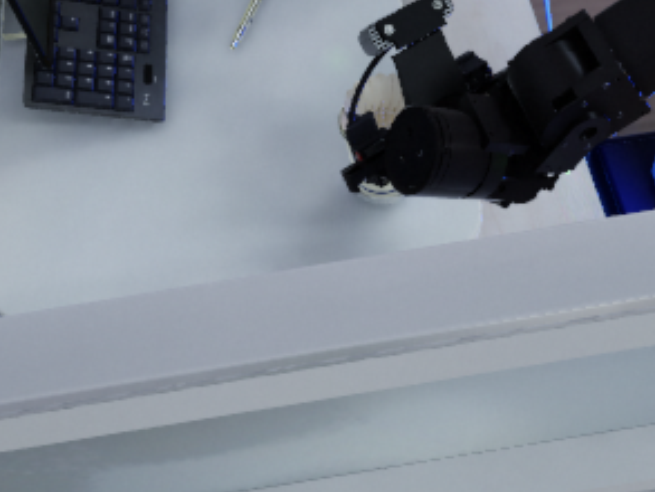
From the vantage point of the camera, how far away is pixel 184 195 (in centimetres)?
95.0

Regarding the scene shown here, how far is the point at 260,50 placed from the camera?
1.042 m

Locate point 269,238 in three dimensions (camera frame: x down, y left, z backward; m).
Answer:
(-0.007, 0.054, -0.918)

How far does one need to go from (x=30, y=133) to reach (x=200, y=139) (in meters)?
0.177

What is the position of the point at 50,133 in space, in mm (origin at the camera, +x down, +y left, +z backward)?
(-114, 281, -1003)

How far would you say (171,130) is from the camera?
99.4cm

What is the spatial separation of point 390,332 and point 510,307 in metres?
0.055

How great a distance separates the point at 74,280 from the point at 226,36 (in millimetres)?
319

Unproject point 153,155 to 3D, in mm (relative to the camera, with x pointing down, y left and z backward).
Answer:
(-89, 172, -979)

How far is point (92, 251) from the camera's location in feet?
3.032

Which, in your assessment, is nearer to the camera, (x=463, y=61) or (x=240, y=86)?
(x=463, y=61)

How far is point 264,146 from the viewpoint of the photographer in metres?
0.975

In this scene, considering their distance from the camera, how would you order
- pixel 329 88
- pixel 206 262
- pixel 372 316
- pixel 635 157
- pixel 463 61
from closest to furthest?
pixel 372 316 → pixel 463 61 → pixel 206 262 → pixel 329 88 → pixel 635 157

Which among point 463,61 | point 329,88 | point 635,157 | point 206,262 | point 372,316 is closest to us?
point 372,316

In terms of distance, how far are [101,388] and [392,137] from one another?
321mm

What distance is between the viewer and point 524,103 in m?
0.665

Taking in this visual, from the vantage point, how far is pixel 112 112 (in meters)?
0.980

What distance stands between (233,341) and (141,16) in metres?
0.694

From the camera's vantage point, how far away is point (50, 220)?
94.6cm

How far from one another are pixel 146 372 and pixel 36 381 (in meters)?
0.049

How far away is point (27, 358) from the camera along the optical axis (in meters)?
0.447

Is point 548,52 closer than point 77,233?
Yes
